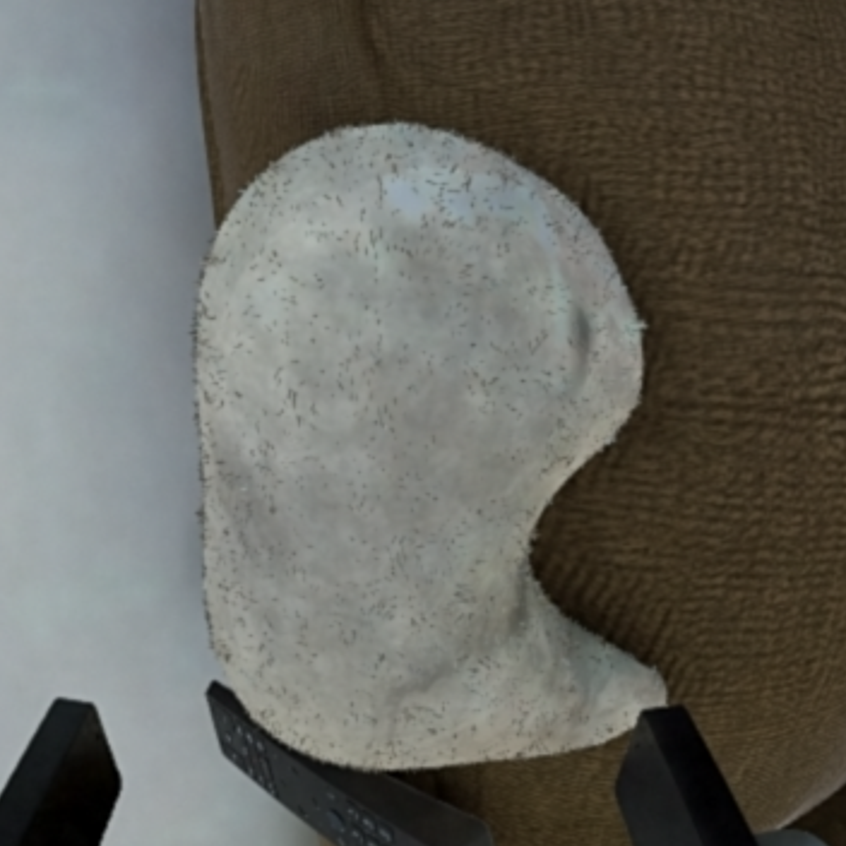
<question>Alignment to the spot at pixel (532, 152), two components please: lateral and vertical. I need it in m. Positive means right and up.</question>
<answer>(0.041, 0.097)</answer>
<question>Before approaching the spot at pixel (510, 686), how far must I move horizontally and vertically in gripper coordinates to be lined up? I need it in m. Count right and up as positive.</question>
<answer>(0.030, -0.015)</answer>
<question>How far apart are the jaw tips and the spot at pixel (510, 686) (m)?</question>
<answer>0.039</answer>
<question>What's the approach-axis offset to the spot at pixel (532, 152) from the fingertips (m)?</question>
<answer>0.084</answer>
